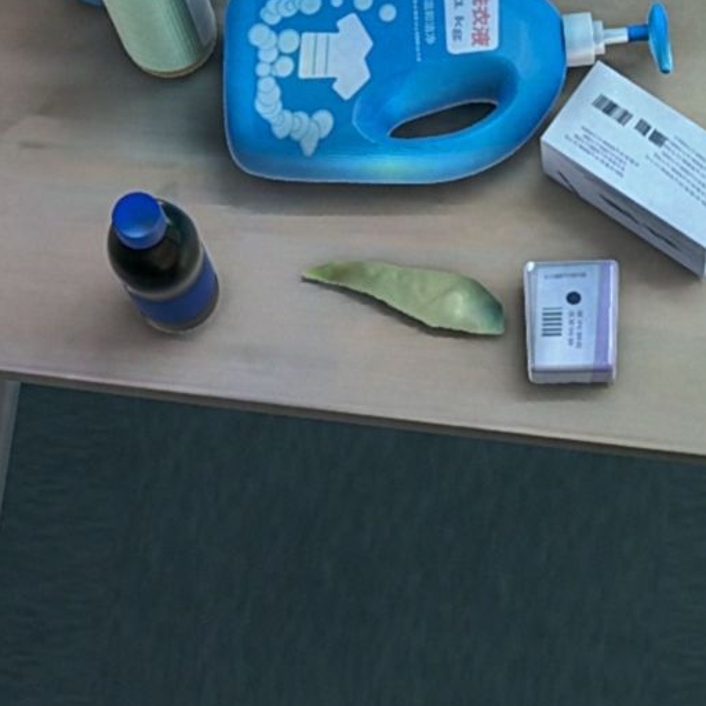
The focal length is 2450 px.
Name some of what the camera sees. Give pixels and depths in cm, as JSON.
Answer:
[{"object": "dark bottle", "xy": [174, 272], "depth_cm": 146.5}, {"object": "blue pump bottle", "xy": [344, 79], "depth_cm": 154.3}, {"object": "white box", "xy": [621, 159], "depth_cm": 151.2}]

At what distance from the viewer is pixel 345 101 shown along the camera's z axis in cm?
153.8

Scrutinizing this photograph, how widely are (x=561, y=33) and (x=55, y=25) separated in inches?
13.50

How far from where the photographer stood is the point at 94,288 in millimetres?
1584

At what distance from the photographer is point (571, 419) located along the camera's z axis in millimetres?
1526

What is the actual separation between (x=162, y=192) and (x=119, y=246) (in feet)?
0.49

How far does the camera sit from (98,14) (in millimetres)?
1641

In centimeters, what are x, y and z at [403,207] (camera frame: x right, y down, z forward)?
(3.2, -9.4, 157.8)

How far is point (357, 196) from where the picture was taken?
5.197ft

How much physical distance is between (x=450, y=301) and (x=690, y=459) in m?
0.18

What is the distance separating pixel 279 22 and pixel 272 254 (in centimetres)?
14.8

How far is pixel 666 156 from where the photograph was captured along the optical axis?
1510 mm

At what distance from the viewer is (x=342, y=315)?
1561 millimetres

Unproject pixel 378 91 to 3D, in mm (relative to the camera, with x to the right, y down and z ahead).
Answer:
(16, -164, 1542)

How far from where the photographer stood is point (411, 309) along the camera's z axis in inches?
60.97
